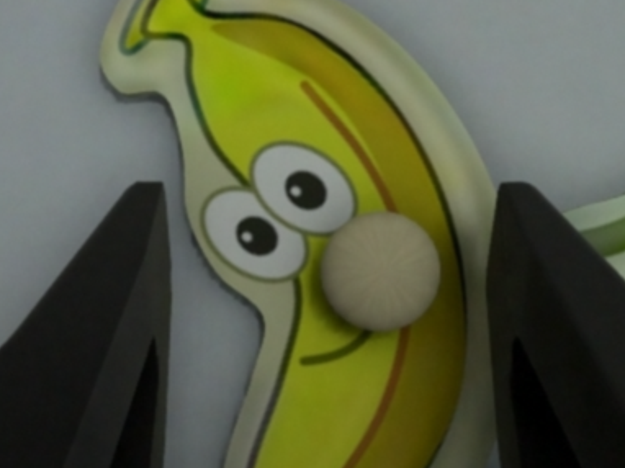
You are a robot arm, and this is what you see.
Prompt: Camera distance of the spot at (231, 74)?
Response: about 14.0 cm

Prompt: Report the depth value at the spot at (218, 357).
Response: about 14.3 cm

Prompt: If I'm looking through this camera, how far away is the spot at (218, 35)?
Response: about 14.0 cm

Prompt: Would you say the spot at (308, 424) lies more than 20 cm from where the camera is? Yes or no?
Response: no

Prompt: Looking at this photo, what's the depth of the spot at (429, 113)?
Response: about 14.0 cm

